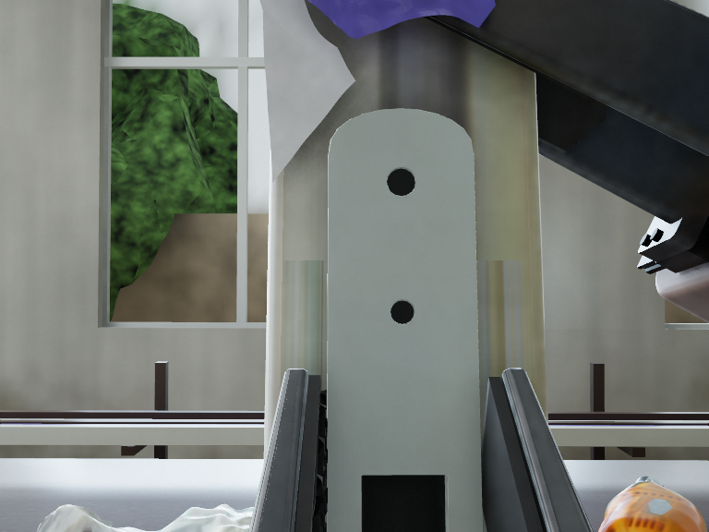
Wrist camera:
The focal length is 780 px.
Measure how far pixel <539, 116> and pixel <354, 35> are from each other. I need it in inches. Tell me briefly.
The estimated distance from pixel <354, 35> to pixel <539, 116> is 2.7 in.
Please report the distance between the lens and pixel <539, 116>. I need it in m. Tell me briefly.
Pixel <539, 116> lies at roughly 0.211 m from the camera.
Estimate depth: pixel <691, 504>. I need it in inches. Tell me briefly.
Along the camera's viewing axis, pixel <691, 504> is 32.1 in out.
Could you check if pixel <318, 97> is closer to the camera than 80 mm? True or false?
false
